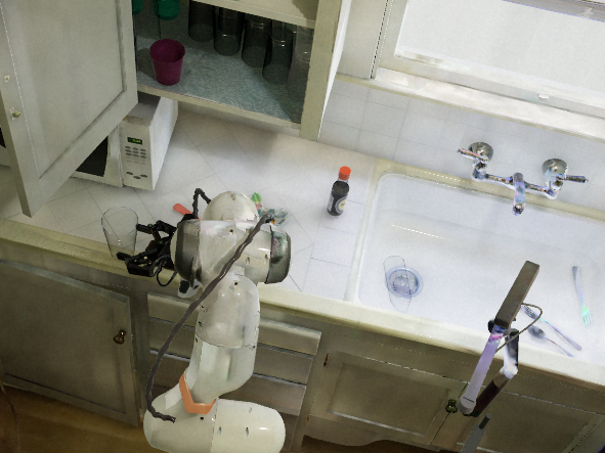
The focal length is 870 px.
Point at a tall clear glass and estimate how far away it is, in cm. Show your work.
Location: (117, 225)
Edge pixels: (104, 234), (137, 234)
Apparent size = 137 - 104 = 33 px
Physical size ≈ 7.5 cm
Depth = focal length * physical size / apparent size = 870 * 7.5 / 33 = 197.7 cm
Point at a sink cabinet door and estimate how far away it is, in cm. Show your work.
Location: (349, 394)
Edge pixels: (319, 381), (448, 413)
Apparent size = sqrt((448 - 319)^2 + (413 - 381)^2) = 133 px
Physical size ≈ 37.4 cm
Depth = focal length * physical size / apparent size = 870 * 37.4 / 133 = 244.6 cm
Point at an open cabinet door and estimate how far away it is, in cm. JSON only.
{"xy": [74, 54], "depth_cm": 167.4}
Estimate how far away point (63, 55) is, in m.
1.642
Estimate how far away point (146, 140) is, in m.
2.111
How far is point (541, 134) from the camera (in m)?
2.278
